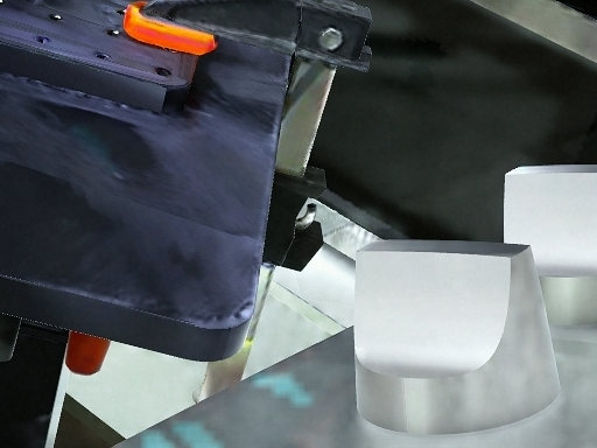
Q1. What's the range knob at (418, 354)'s width?
A1. 1.8 inches

Q2. What depth does the camera see the range knob at (418, 354) at?
A2. 12.6 inches

